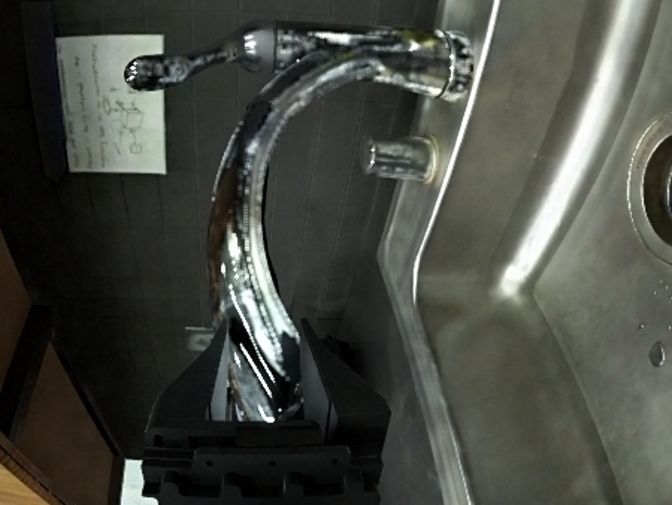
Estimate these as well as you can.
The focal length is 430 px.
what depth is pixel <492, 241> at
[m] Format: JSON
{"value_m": 0.447}
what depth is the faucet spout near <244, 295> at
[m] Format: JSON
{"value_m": 0.211}
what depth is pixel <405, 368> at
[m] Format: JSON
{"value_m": 0.469}
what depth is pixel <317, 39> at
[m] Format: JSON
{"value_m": 0.302}
